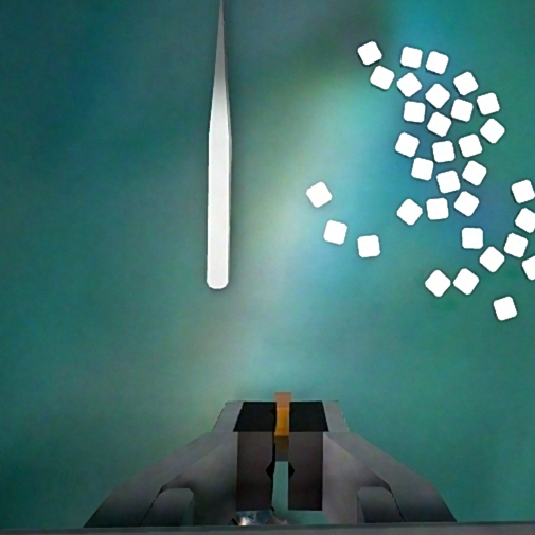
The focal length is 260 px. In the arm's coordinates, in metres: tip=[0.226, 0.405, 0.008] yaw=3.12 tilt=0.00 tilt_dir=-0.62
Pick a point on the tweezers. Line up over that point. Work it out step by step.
Tweezers: at (224, 160)
Going straight down, the gripper lands at: (286, 370)
Gap right in the image ≈ -0.029 m
Gap up in the image ≈ 0.095 m
Image right, in the arm's axes = (cos(yaw), sin(yaw)) = (cos(3.12), sin(3.12)) = (-1.000, 0.022)
Image up, in the arm's axes = (-sin(yaw), cos(yaw)) = (-0.022, -1.000)
Move = gap right * image right + gap up * image up = -0.029 * (-1.000, 0.022) + 0.095 * (-0.022, -1.000) = (0.027, -0.096) m
Goal = tip + move = (0.226, 0.405) + (0.027, -0.096) = (0.253, 0.309) m
Length of the move = sqrt(0.027^2 + (-0.096)^2) = 0.100 m
Lined up before the move (within 0.02 m)? 0.100 >= 0.02, so no
